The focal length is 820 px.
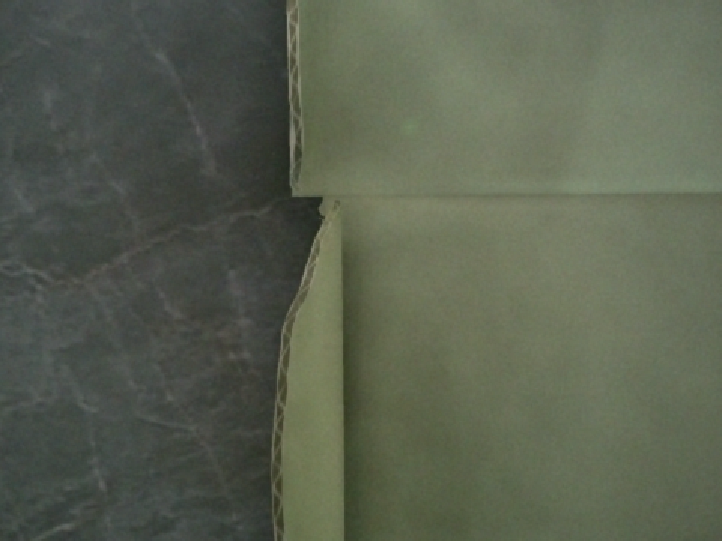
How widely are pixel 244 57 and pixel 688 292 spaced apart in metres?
0.076

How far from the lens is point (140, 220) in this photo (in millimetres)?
134

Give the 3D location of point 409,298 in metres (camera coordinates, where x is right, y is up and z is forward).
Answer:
(0.007, -0.004, 0.111)

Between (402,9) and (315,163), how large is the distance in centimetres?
2.4

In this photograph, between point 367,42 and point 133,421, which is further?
point 133,421

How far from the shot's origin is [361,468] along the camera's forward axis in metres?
0.109

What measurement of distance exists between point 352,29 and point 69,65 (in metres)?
0.051

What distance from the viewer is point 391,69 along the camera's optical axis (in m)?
0.111

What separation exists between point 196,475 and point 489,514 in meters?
0.054

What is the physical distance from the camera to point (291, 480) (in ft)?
0.245

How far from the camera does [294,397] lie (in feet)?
0.251

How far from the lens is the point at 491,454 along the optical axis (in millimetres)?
110

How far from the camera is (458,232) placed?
11.2 centimetres

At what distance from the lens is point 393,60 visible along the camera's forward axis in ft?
0.364

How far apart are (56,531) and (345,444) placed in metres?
0.062

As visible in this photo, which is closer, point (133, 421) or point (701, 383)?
point (701, 383)

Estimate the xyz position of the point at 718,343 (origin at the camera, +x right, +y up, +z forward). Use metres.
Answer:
(0.049, -0.010, 0.113)

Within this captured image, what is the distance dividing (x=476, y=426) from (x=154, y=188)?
65mm

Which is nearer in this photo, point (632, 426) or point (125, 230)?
point (632, 426)

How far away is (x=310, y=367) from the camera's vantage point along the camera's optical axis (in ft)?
0.279

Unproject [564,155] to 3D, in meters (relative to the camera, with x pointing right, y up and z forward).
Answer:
(0.028, 0.016, 0.113)
